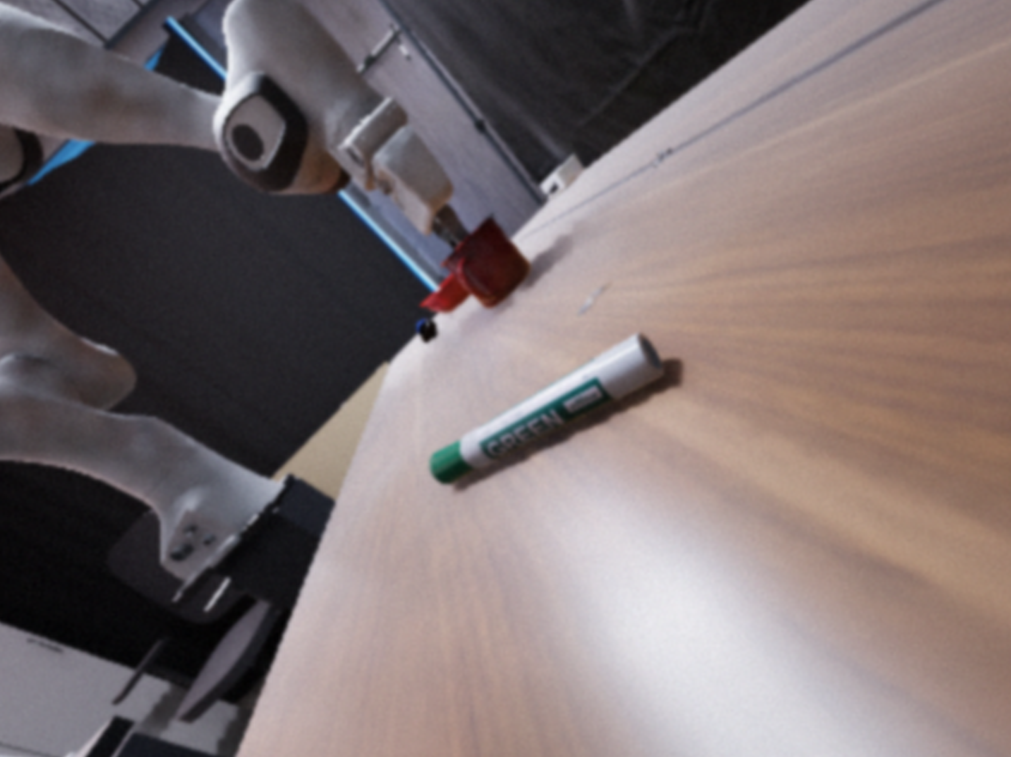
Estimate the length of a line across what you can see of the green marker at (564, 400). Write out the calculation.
Real size ≈ 9.4 cm
Opposite edges: (464, 457), (656, 350)
Size in the image = sqrt((656 - 464)^2 + (457 - 350)^2) = 220 px
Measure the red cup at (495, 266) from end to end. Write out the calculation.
Real size ≈ 7.8 cm
Opposite edges: (466, 239), (517, 287)
Size in the image = sqrt((517 - 466)^2 + (287 - 239)^2) = 70 px
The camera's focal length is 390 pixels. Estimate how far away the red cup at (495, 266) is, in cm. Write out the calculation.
Distance = focal length * real size / size in the image = 390 * 7.8 / 70 = 43.5 cm
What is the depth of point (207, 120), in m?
0.493
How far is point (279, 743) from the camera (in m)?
0.147
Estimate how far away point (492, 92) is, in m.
1.026
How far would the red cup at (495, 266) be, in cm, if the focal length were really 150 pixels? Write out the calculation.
Distance = focal length * real size / size in the image = 150 * 7.8 / 70 = 16.7 cm
